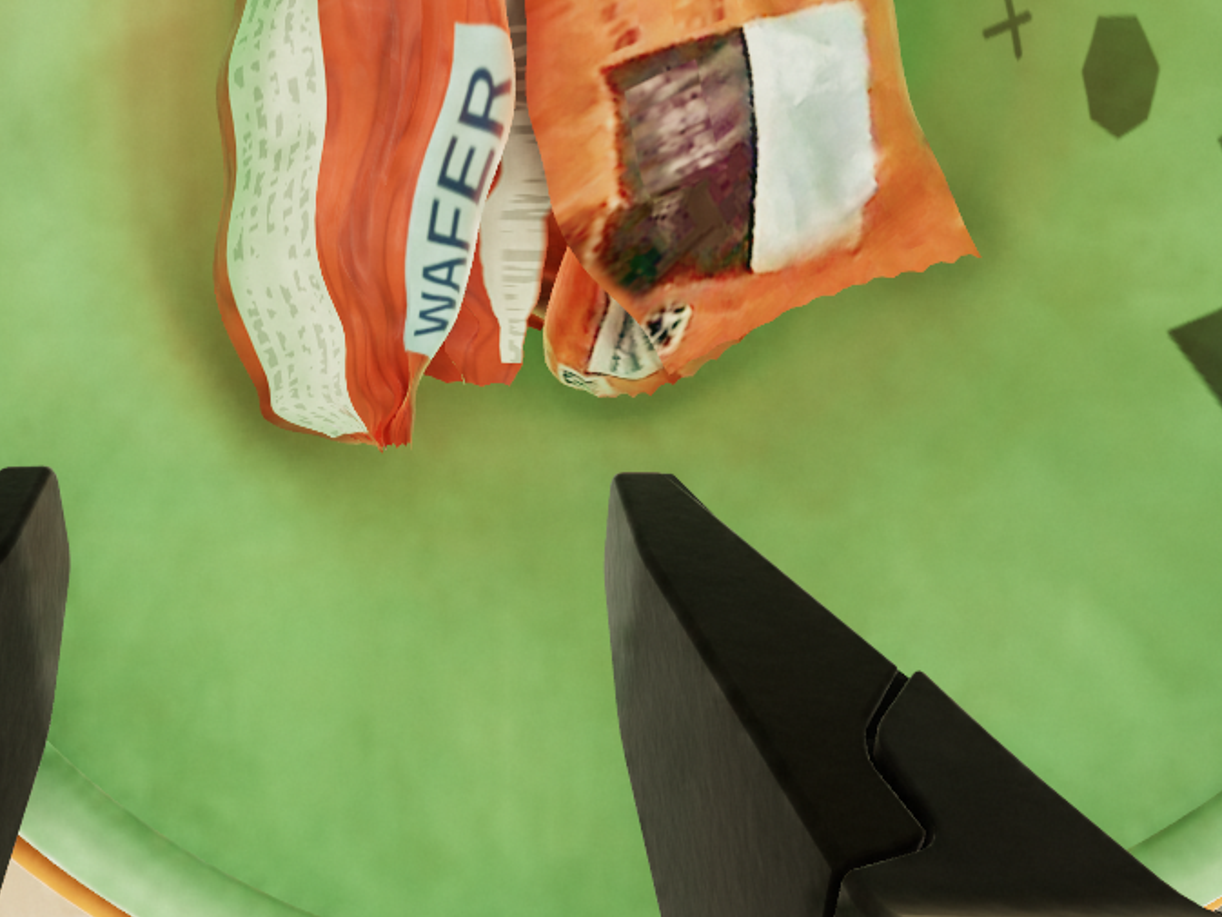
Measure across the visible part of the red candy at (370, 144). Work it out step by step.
Real size ≈ 3.6 cm
Endpoints: (221, 142), (504, 147)
Size in pixels = √((504 − 221)² + (147 − 142)²) = 283 px
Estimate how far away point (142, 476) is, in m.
0.17
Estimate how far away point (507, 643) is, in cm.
19.4
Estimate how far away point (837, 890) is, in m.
0.07
